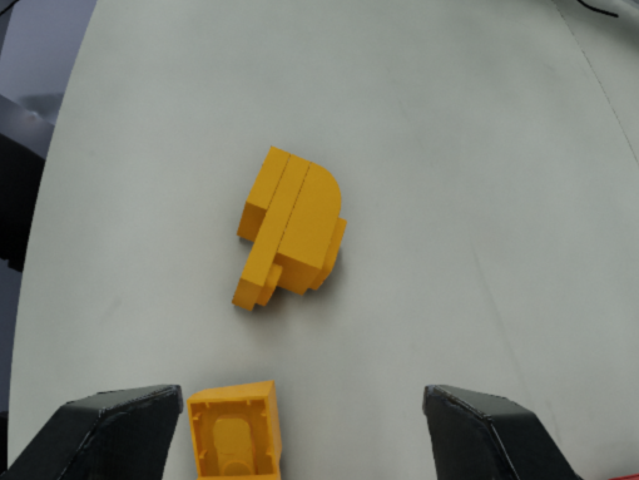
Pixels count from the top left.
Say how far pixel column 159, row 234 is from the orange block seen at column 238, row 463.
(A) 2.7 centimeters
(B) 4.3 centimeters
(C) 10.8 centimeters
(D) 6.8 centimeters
(C)

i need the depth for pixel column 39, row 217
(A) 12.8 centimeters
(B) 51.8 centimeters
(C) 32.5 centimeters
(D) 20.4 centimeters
(D)

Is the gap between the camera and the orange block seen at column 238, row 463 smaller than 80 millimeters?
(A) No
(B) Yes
(A)

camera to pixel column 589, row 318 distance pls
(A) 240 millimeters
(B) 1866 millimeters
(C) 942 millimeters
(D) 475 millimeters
(A)

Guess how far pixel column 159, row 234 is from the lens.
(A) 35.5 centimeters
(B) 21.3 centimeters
(B)

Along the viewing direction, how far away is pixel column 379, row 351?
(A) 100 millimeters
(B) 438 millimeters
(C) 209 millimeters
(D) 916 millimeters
(C)

